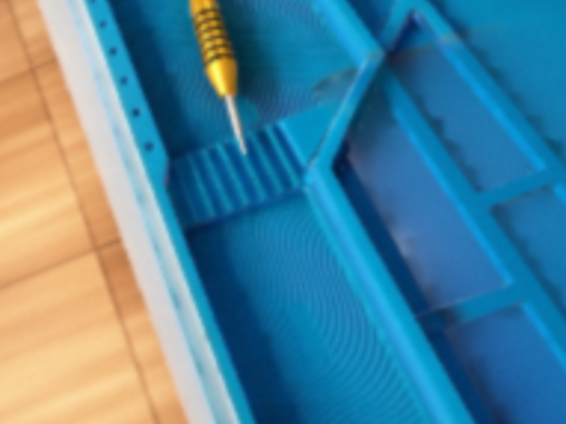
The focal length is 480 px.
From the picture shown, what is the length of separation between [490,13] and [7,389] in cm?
120.1

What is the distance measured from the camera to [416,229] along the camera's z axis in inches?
7.11

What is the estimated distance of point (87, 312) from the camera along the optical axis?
111.8 centimetres

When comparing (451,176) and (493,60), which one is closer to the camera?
(451,176)

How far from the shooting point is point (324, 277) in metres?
0.171

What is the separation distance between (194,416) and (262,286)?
4.5cm

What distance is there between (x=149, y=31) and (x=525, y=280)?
151 millimetres

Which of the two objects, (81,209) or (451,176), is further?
(81,209)

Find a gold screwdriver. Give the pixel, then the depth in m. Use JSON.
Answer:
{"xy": [205, 13], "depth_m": 0.181}

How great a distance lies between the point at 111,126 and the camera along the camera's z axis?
17.6 cm

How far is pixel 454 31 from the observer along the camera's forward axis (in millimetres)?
207

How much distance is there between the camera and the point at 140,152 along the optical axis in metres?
0.162

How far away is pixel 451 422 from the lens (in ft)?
0.512

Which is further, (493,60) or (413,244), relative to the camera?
(493,60)

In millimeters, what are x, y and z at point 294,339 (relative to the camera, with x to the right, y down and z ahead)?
(0, 38, 163)

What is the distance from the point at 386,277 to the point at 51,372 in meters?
1.127

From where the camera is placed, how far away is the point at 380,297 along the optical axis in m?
0.165

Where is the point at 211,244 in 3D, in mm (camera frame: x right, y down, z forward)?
(-26, 11, 167)
